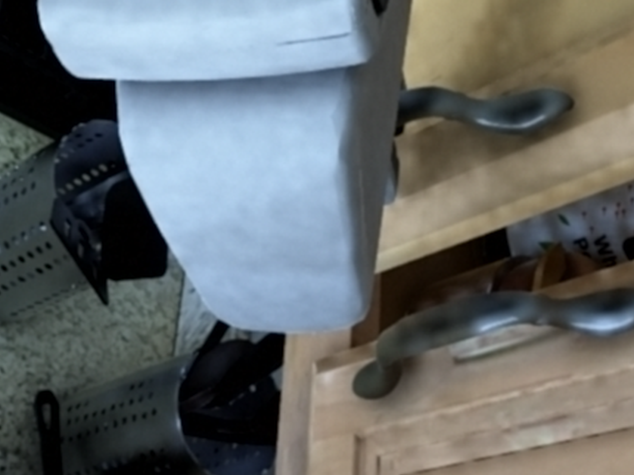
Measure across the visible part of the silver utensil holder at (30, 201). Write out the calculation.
True span ≈ 11.5 cm
Edge pixels: (10, 168), (85, 290)
Apparent span = √((85 − 10)² + (290 − 168)²) = 143 px
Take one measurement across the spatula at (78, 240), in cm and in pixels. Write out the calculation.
True span ≈ 6.6 cm
Edge pixels: (53, 202), (107, 284)
Apparent span = √((107 − 53)² + (284 − 202)²) = 98 px
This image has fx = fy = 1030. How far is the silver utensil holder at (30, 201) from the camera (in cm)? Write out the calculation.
Depth = focal length × true span / apparent span = 1030 × 11.5 / 143 = 82.8 cm
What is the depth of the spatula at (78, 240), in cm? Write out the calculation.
Depth = focal length × true span / apparent span = 1030 × 6.6 / 98 = 69.4 cm
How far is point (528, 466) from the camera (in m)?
0.34
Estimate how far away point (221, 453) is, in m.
0.90
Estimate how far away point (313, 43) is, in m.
0.19
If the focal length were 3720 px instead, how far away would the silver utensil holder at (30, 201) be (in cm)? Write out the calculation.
Depth = focal length × true span / apparent span = 3720 × 11.5 / 143 = 299.2 cm
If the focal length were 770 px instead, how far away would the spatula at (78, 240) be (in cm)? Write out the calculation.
Depth = focal length × true span / apparent span = 770 × 6.6 / 98 = 51.9 cm
